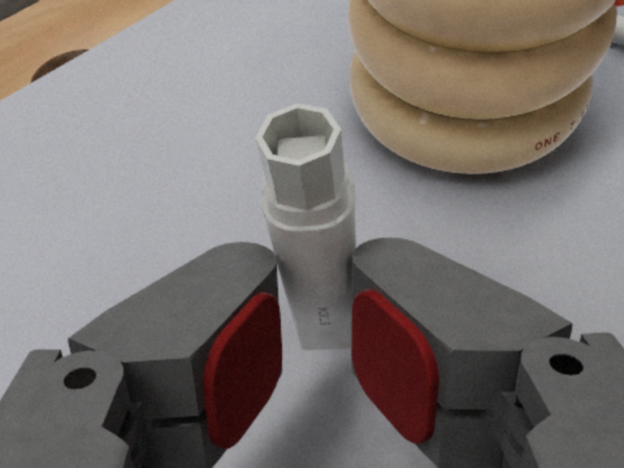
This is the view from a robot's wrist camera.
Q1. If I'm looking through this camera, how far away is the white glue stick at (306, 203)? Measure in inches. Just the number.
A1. 5.7

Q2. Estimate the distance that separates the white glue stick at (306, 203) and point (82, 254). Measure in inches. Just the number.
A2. 6.2

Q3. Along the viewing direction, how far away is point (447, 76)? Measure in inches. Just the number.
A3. 9.4

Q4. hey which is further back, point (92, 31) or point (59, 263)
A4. point (92, 31)

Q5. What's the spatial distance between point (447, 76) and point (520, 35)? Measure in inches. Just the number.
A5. 1.1

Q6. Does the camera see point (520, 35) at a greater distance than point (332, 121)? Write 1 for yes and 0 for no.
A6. 1

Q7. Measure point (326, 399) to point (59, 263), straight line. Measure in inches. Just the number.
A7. 4.9

